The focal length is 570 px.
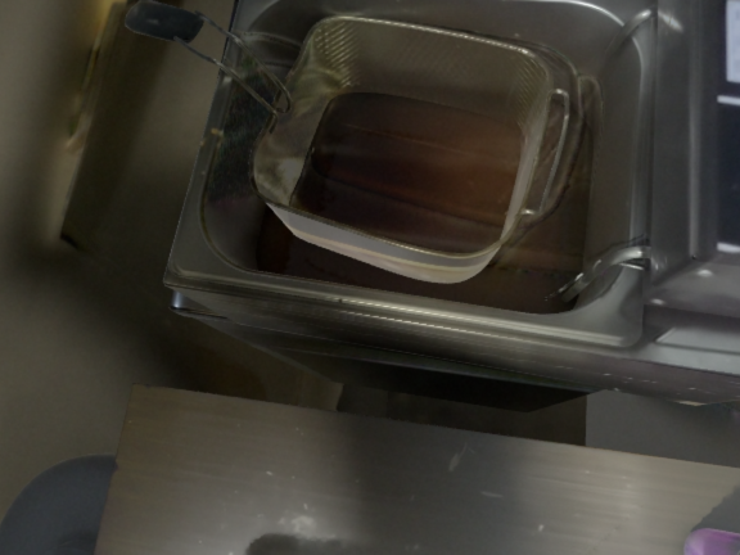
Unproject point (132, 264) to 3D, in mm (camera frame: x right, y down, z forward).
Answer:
(-677, -38, 1609)

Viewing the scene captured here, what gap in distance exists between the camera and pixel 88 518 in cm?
115.9

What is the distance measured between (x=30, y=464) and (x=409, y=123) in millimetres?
1480

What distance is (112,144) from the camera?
1726 millimetres

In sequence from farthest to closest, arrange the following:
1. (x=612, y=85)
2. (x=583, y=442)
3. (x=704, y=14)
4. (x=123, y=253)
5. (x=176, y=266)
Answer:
1. (x=123, y=253)
2. (x=583, y=442)
3. (x=612, y=85)
4. (x=176, y=266)
5. (x=704, y=14)

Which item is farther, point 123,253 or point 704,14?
point 123,253

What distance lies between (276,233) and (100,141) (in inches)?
57.65

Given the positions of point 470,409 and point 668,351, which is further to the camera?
point 470,409

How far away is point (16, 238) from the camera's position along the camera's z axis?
5.512 ft

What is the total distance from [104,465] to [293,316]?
0.991 metres

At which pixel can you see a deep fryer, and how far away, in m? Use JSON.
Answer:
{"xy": [713, 371], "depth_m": 0.351}

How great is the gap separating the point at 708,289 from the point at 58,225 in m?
1.762

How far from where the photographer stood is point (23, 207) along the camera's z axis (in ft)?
5.596

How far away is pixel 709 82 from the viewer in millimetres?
299

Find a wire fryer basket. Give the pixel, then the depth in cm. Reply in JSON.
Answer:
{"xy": [413, 63], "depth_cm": 50.6}

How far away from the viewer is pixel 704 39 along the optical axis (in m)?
0.306

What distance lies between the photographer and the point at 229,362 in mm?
1497

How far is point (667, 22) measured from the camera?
350mm

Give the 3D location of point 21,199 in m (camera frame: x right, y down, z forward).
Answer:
(-1.069, -0.238, 1.714)
